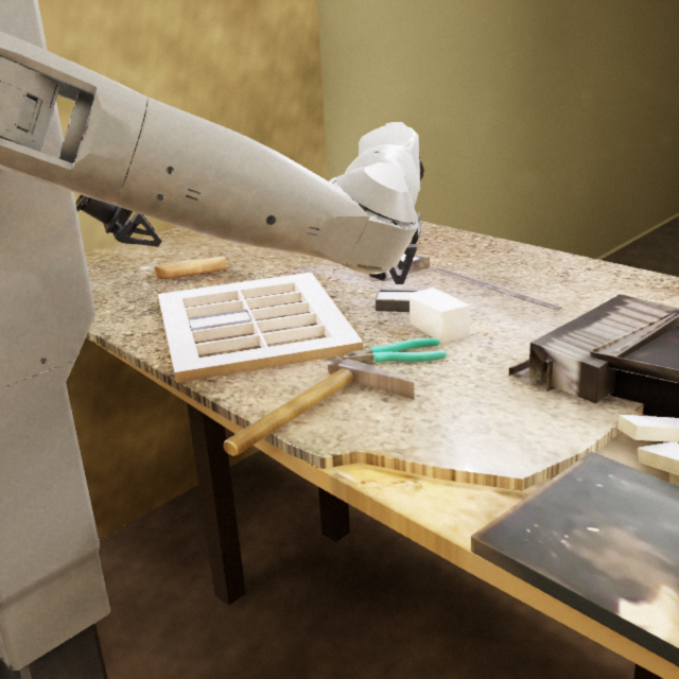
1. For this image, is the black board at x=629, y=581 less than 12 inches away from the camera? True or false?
False
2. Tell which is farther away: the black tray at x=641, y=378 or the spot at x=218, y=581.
The spot at x=218, y=581 is the more distant one.
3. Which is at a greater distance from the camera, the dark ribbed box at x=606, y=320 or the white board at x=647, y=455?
That's the dark ribbed box.
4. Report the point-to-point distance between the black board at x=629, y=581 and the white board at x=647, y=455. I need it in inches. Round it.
I'd say 9 inches.
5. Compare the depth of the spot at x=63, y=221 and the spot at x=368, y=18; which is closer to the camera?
The spot at x=63, y=221 is the nearer one.
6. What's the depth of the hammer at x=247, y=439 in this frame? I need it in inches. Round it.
41 inches from the camera.
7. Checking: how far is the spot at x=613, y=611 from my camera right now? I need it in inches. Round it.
Looks like 29 inches.
